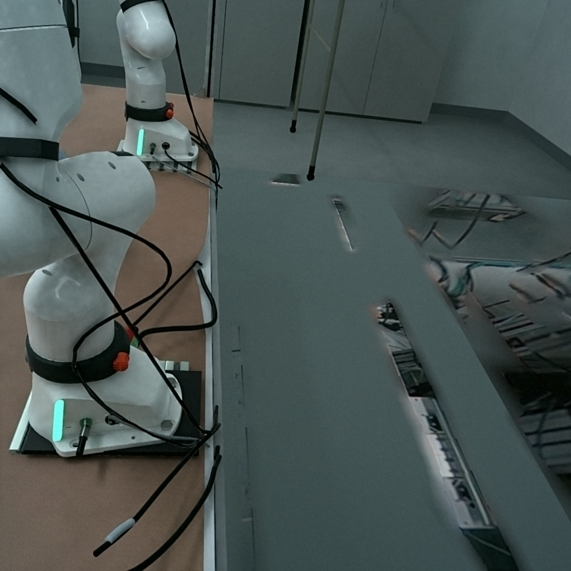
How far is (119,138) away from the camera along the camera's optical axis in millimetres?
1795

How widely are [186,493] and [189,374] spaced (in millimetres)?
219

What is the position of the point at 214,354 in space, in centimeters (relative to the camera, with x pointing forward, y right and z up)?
(106.6, -13.4, -13.1)

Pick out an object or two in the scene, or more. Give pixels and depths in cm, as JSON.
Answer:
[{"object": "cables", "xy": [178, 279], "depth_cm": 114.9}]

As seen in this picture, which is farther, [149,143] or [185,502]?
[149,143]

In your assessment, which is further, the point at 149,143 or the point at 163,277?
the point at 149,143

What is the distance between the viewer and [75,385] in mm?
751

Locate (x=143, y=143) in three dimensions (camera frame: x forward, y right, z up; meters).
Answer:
(1.618, -0.412, 0.412)

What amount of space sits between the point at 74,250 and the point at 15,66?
201mm

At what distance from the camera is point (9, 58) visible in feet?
1.80

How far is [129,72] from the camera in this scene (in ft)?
5.06

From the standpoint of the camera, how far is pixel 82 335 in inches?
28.11

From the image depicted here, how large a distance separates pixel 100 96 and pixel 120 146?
0.52m

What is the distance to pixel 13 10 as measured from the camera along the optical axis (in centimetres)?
53.5

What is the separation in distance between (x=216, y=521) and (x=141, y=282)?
1.790 ft

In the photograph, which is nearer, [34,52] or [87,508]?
[34,52]

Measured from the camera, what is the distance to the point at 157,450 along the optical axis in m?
0.80

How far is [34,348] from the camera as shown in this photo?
0.73m
